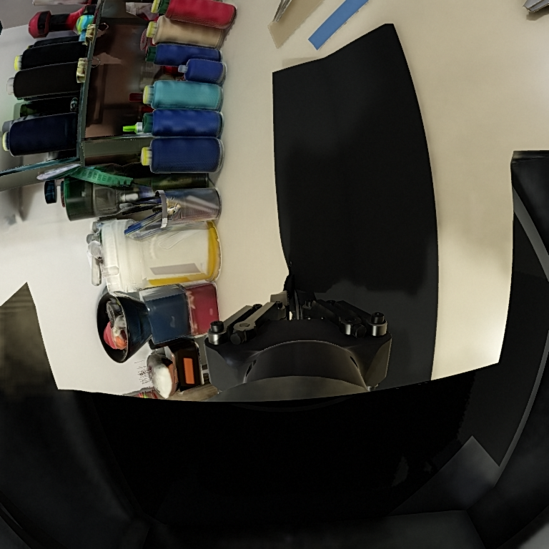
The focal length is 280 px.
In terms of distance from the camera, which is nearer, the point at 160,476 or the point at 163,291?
the point at 160,476

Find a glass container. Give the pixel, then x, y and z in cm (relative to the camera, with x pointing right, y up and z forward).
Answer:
[86,148], at (-28.2, 18.9, 31.5)

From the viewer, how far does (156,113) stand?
29.6 cm

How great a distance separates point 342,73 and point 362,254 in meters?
0.148

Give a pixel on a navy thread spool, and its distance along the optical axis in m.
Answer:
(37, 129), 0.232 m

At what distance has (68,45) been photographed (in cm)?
21.4

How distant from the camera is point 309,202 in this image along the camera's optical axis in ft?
0.713

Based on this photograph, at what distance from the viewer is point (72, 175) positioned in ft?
0.993

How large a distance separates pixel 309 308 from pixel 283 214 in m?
0.096

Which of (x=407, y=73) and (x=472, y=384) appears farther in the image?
(x=407, y=73)

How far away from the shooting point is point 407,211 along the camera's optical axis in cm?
16.6

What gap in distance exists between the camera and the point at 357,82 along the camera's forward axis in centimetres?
16.8

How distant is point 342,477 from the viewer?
0.017 m

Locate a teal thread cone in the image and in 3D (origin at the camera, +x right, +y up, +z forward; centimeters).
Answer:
[194,96], at (-11.1, 24.8, 31.8)

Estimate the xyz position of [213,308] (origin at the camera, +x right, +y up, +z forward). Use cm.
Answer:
(-10.7, -5.9, 47.1)

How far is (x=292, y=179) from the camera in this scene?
0.219m

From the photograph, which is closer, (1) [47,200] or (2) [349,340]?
(2) [349,340]

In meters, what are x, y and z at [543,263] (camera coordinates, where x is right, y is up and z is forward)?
(0.021, 0.001, 0.014)

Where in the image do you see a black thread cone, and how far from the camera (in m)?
(32,81), 0.200 m

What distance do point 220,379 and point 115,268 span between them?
0.298m

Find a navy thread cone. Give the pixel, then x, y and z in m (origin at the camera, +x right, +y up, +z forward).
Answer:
[209,149], at (-0.090, 0.173, 0.348)
